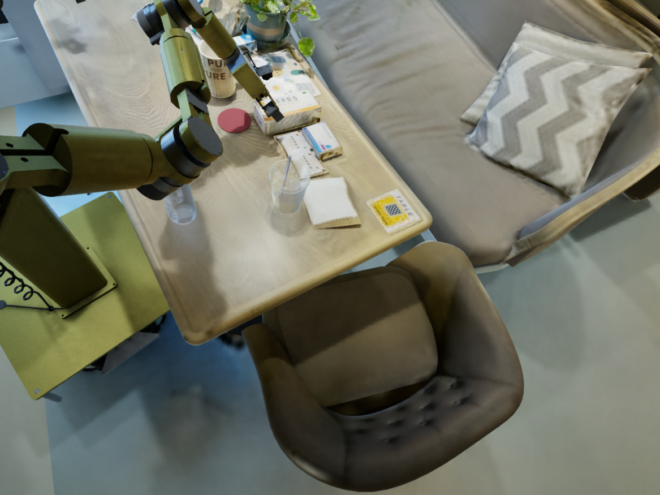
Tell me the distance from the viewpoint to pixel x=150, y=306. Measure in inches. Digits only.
49.7
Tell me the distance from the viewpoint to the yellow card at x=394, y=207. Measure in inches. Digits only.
41.2
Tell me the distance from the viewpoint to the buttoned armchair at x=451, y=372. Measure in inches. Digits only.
41.6
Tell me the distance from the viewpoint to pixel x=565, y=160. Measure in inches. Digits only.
52.8
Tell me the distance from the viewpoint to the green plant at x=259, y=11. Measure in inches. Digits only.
45.7
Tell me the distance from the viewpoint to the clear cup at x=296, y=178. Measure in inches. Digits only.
35.6
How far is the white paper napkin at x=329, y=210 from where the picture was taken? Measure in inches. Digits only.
39.6
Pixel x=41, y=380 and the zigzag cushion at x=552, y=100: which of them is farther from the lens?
zigzag cushion at x=552, y=100
